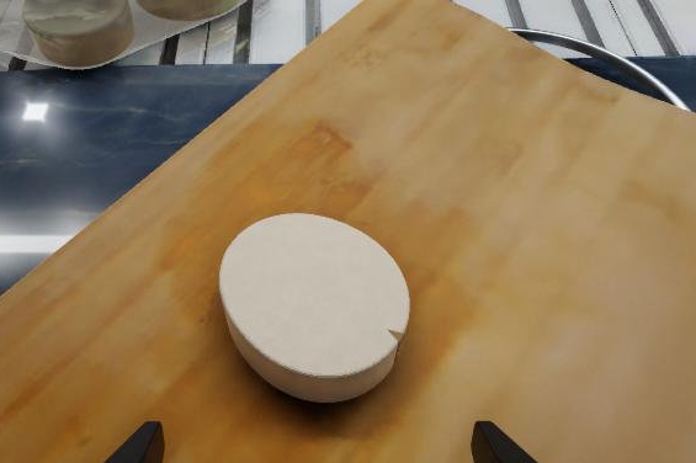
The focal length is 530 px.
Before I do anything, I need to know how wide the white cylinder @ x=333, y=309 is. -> The true width of the white cylinder @ x=333, y=309 is 6.2 centimetres.
